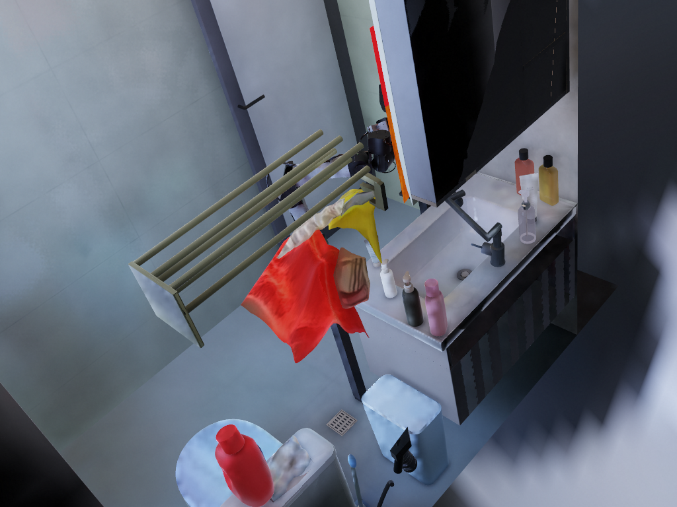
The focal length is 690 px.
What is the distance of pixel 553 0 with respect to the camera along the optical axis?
1953 mm

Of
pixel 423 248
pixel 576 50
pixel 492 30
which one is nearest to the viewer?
pixel 492 30

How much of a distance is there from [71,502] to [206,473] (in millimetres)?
781

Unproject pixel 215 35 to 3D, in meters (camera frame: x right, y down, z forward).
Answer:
(-0.517, -0.921, 2.913)

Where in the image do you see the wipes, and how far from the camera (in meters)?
(295, 457), 2.003 meters

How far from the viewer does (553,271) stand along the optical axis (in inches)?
110.58

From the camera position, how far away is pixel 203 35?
290.0 centimetres

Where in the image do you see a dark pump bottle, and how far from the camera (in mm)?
[413, 295], 2153 mm

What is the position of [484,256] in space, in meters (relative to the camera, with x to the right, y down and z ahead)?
(0.550, 0.011, 2.608)

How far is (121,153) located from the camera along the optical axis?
2.82 m

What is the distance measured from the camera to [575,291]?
2.82m

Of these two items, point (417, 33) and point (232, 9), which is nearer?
point (417, 33)

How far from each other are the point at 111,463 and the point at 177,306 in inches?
75.78

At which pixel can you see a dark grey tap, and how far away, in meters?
(496, 249), 2.317 meters

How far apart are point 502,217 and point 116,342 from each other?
1.78 meters

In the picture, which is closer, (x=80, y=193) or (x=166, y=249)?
(x=80, y=193)

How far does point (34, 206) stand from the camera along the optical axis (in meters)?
2.64

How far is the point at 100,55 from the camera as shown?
262.5 cm

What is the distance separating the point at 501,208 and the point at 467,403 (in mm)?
737

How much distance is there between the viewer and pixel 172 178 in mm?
3037

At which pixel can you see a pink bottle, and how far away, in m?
(440,323), 2.142 m
